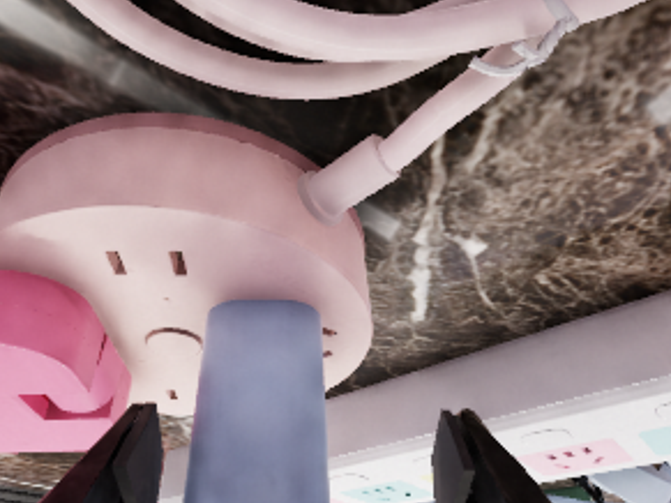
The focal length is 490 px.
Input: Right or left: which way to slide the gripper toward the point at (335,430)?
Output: Right.
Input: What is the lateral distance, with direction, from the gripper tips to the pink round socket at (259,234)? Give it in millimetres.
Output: Left: 7 mm.
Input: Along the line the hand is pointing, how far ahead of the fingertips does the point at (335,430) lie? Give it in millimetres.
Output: Roughly 66 mm.
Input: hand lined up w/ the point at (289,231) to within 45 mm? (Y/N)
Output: Y.
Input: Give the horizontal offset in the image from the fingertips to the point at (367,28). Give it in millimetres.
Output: Right: 10 mm.
